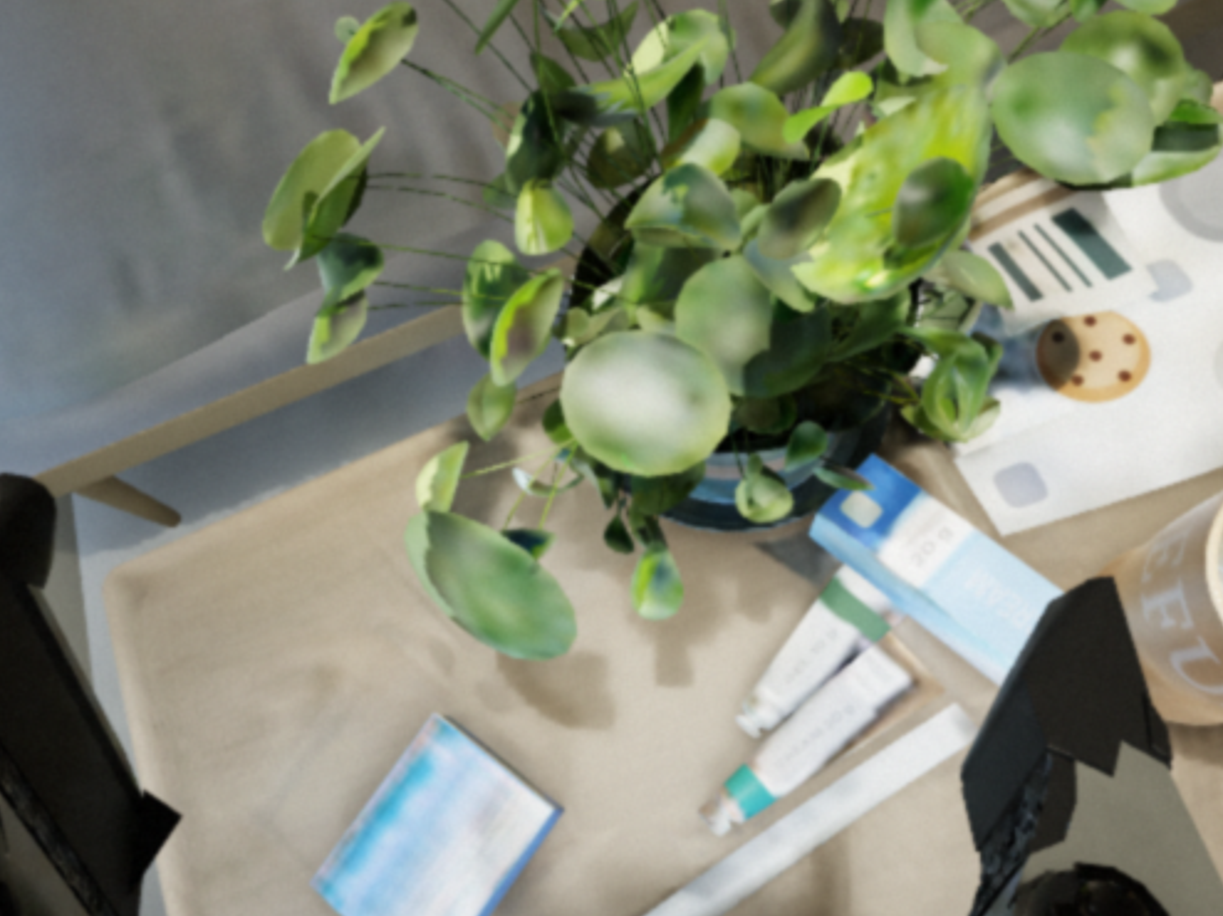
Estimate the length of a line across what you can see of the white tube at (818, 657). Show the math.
Physical size ≈ 9.0 cm
Edge pixels: (763, 727), (876, 587)
Size in pixels = √((876 − 763)² + (727 − 587)²) = 180 px
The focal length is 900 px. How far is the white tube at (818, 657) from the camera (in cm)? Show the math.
Depth = focal length × physical size ÷ size in pixels = 900 × 9.0 ÷ 180 = 45.0 cm
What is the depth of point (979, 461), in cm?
44.4
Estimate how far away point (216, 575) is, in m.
0.530
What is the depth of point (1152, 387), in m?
0.434
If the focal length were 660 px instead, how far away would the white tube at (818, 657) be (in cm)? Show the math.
Depth = focal length × physical size ÷ size in pixels = 660 × 9.0 ÷ 180 = 33.0 cm
